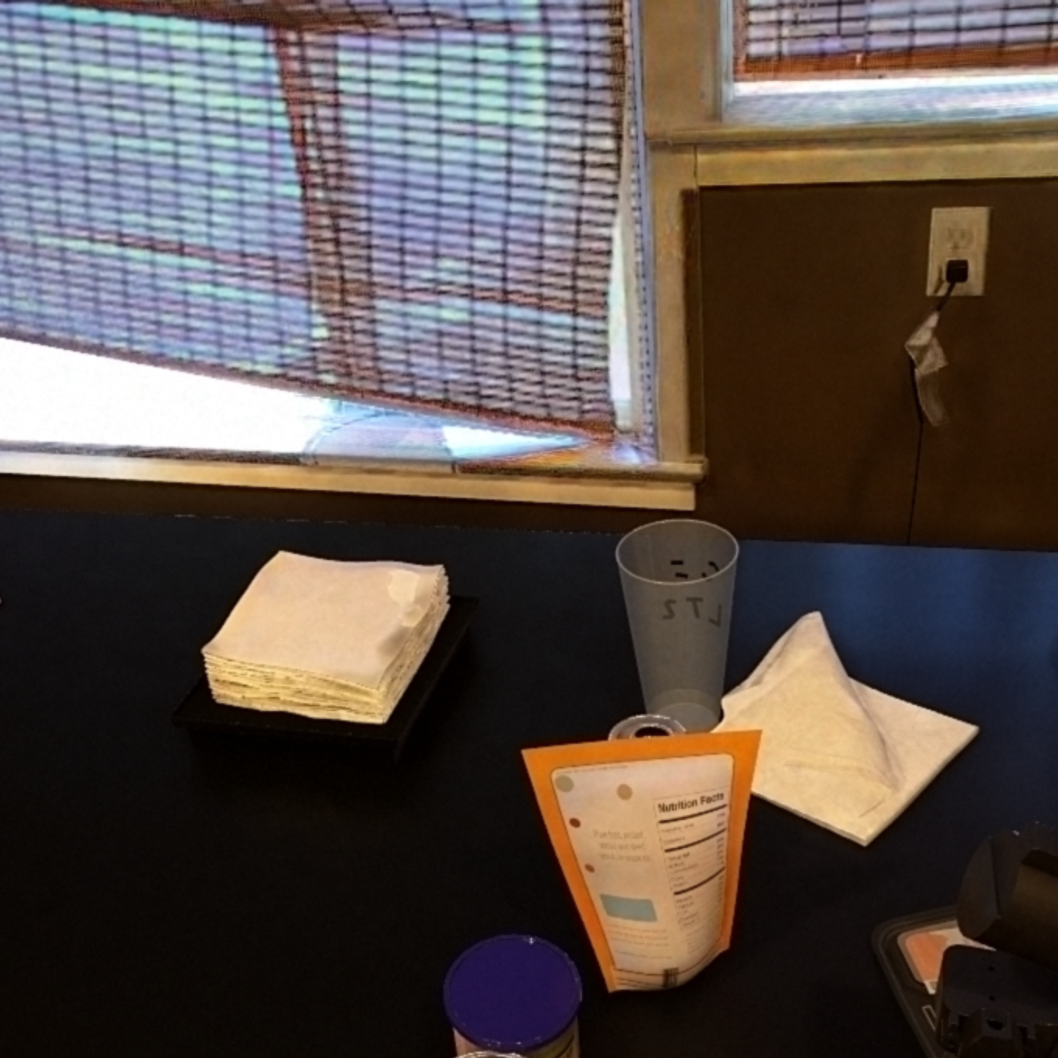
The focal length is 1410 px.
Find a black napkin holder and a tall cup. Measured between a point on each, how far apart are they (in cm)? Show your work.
Black napkin holder: pixel (246, 728), depth ≈ 119.2 cm
Tall cup: pixel (657, 567), depth ≈ 114.0 cm
Difference in the image plane ≈ 36.5 cm
Depth difference = 119.2 − 114.0 = 5.2 cm
Straight-line distance = √(difference in the image plane² + depth difference²) = √(36.5² + 5.2²) = 36.9 cm
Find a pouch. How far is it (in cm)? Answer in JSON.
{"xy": [665, 819], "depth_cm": 89.2}
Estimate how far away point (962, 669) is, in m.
1.19
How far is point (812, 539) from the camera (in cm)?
207.0
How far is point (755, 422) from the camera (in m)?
1.99
